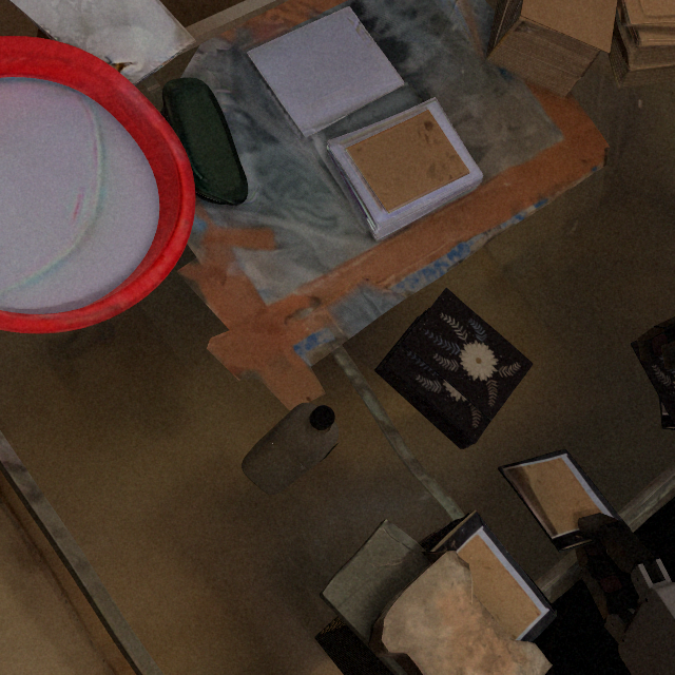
The real-world distance between pixel column 341, row 235 and pixel column 257, row 331 is approximately 21 cm.
Pixel column 341, row 235 appears at a camera distance of 187 cm.
In the comparison between pixel column 640, row 61 and pixel column 257, row 331, the closer to the camera is pixel column 257, row 331.
Pixel column 413, row 139 is at a depth of 193 cm.
